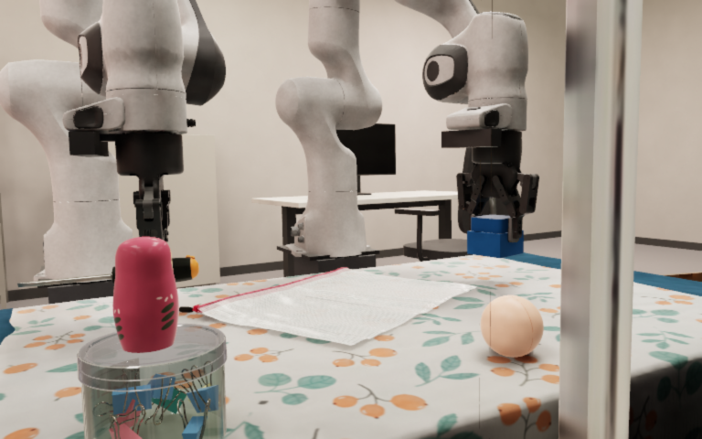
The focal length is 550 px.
Guess the length of the pink nesting doll. Answer in centimeters. Round it. Answer in a sentence.
Measured along its longest side, the pink nesting doll is about 7 cm.
Which is closer to where the photo was taken from, the pink nesting doll or the blue block? Answer in a sentence.
When the pink nesting doll and the blue block are compared by distance to the camera, the closer is the pink nesting doll.
Nearer to camera: the white pouch, or the peach ball? Answer in a sentence.
Between the white pouch and the peach ball, the one that comes first in depth is the peach ball.
